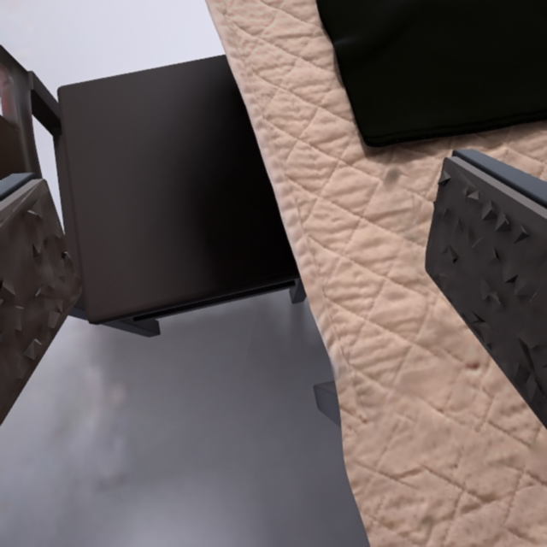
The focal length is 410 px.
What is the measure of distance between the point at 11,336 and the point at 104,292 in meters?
0.580

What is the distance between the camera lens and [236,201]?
0.634m

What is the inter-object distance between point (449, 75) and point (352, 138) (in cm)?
8.4

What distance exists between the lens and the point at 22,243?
0.065 meters

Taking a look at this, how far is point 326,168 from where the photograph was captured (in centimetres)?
27.2

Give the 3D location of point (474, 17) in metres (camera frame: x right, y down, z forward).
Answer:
(0.146, -0.186, 0.297)

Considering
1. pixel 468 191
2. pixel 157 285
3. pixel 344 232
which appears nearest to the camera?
pixel 468 191

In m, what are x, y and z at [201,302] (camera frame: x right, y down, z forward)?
(-0.147, 0.060, 0.834)

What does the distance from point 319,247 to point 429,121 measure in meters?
0.114

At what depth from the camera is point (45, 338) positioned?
70 mm

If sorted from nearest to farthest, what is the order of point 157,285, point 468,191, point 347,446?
point 468,191
point 347,446
point 157,285

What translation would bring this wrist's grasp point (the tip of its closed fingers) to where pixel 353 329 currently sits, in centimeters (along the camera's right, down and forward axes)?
(5.2, 4.3, 16.5)

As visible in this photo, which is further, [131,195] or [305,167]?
[131,195]

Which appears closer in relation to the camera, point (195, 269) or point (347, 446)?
point (347, 446)

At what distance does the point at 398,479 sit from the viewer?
0.757 ft

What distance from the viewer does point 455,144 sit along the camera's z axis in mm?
280

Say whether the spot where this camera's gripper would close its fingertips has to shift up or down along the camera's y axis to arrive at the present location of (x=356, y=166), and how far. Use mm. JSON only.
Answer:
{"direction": "up", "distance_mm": 63}

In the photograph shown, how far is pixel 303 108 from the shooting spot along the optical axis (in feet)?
0.922

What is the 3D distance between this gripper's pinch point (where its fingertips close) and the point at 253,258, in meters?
0.533

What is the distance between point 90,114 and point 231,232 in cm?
30.9

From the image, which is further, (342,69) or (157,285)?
(157,285)

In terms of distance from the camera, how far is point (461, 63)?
28.8 centimetres

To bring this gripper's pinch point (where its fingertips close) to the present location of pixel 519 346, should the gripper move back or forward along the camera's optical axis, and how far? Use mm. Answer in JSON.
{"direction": "back", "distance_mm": 24}

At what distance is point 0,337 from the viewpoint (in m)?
0.057

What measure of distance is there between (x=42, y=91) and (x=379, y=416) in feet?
2.242

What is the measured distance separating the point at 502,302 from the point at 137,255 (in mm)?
603

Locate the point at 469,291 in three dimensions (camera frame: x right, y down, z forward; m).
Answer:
(0.034, 0.003, 0.070)
